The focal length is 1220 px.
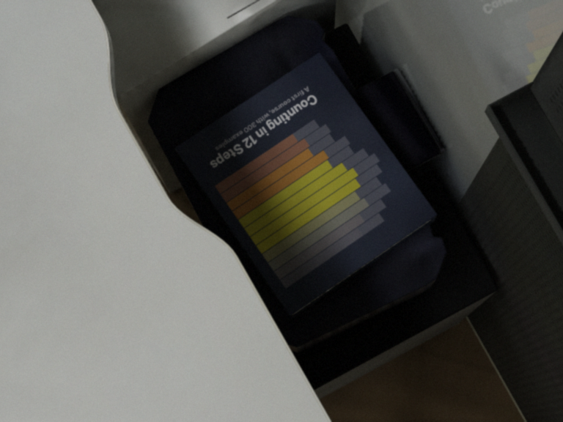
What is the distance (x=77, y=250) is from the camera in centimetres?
118.1

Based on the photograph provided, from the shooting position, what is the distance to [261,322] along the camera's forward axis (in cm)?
116.2

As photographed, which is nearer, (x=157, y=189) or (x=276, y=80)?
(x=157, y=189)

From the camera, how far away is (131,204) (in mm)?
1188

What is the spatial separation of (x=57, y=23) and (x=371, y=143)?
1.271ft

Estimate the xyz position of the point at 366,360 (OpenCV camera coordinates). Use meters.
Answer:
(0.103, 0.181, 1.480)

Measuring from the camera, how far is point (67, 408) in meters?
1.153

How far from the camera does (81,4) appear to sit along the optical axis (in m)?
1.228

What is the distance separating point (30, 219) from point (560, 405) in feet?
2.420

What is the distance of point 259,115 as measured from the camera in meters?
1.412

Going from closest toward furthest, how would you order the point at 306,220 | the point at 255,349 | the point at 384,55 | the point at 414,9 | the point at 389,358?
the point at 255,349 → the point at 414,9 → the point at 306,220 → the point at 384,55 → the point at 389,358

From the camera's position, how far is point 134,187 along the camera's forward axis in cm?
119.1

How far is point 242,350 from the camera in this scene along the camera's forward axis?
3.799ft

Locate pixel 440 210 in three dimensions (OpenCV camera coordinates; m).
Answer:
(0.198, 0.000, 1.511)

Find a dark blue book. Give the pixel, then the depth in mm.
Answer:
(297,185), 1395 mm

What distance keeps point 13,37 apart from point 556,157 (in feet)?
1.816

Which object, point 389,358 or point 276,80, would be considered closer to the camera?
point 276,80

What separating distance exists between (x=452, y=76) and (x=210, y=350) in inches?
14.79
